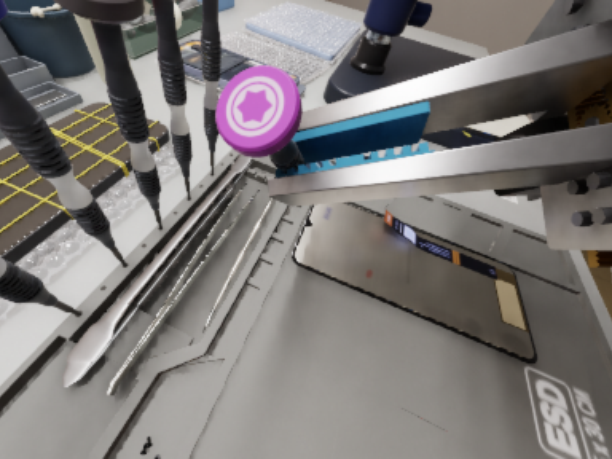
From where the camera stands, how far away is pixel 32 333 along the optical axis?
3.88 inches

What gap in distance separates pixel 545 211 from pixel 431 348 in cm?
10.0

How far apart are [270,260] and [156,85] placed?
255mm

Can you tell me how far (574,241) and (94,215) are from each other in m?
0.15

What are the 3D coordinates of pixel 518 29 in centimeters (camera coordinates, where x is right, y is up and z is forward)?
(98.0, 95.5, 127.7)

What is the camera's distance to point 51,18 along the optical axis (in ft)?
0.60

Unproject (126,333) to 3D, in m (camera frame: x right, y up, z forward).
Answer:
(-0.091, -0.052, 0.107)

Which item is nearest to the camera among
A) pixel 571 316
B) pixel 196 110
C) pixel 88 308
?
pixel 88 308

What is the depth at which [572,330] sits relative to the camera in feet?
0.61

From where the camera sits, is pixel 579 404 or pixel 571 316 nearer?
pixel 579 404

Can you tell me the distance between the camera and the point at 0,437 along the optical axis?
7.8 cm

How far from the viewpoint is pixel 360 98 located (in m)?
0.07

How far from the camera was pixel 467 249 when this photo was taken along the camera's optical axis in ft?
0.67

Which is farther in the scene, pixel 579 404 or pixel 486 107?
pixel 579 404

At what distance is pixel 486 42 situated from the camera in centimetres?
133.2

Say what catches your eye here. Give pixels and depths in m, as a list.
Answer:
- purple-capped screwdriver [243, 118]: 0.050 m
- steel tweezers [120, 373]: 0.093 m
- phone screen [443, 271]: 0.184 m

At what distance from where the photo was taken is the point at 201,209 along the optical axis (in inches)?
6.02
